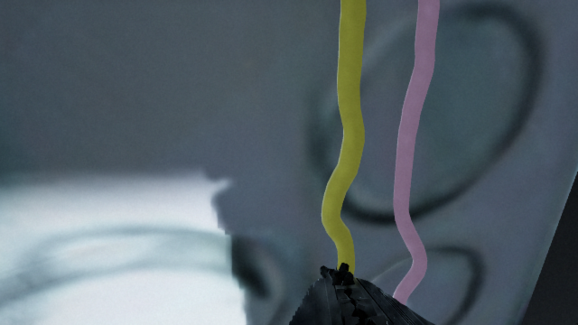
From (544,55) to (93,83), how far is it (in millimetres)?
79

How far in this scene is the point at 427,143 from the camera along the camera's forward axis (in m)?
0.101

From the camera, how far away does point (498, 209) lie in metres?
0.121

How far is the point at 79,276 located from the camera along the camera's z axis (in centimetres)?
8.4

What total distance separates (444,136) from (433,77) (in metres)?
0.015

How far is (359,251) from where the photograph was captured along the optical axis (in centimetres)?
10.9

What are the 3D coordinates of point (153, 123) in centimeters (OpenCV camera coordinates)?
(-1.9, -0.5, 7.3)

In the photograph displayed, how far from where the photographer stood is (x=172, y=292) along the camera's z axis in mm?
94

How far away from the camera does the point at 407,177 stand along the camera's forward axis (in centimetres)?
9.7

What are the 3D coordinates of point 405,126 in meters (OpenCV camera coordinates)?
(0.020, -0.006, 0.090)

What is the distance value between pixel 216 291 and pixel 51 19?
0.188ft

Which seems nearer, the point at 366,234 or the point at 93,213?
the point at 93,213

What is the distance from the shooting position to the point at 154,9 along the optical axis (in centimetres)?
6.4

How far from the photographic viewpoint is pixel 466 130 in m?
0.103

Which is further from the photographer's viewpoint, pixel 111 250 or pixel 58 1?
pixel 111 250

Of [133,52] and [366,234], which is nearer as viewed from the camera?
[133,52]
